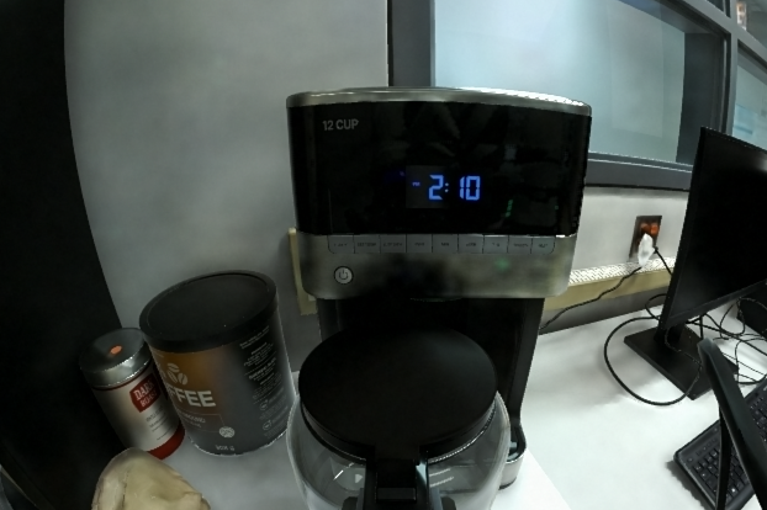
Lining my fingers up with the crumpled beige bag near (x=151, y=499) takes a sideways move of 233mm left.
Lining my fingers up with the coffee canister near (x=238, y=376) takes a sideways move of 162mm left.
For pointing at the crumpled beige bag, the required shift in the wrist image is down.
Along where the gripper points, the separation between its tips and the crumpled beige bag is 98mm.
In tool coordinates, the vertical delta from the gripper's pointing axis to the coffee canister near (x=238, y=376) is 32mm up.
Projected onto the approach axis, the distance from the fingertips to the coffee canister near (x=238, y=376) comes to 181mm.
